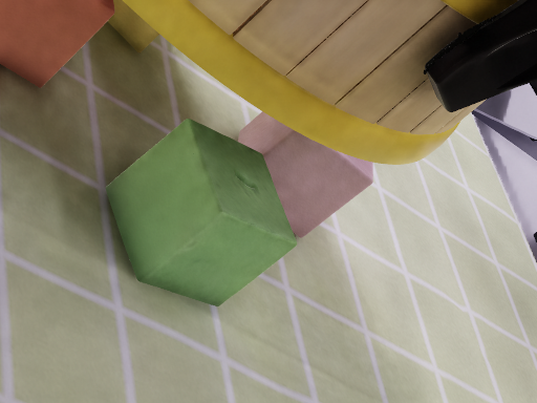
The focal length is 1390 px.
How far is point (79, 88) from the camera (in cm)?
43.3
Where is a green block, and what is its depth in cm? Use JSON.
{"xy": [195, 202], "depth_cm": 38.2}
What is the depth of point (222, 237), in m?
0.384
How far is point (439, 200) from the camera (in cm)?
60.3
